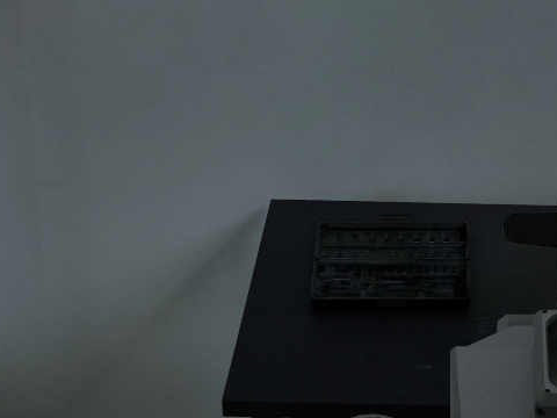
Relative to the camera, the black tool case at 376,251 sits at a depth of 359 centimeters.
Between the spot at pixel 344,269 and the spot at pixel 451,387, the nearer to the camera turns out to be the spot at pixel 451,387.
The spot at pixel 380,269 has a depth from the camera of 353 centimeters.
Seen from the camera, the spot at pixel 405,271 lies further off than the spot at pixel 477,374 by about 135 centimeters.
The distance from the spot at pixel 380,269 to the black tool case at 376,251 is 6 centimeters.
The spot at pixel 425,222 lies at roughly 364 centimeters from the camera.
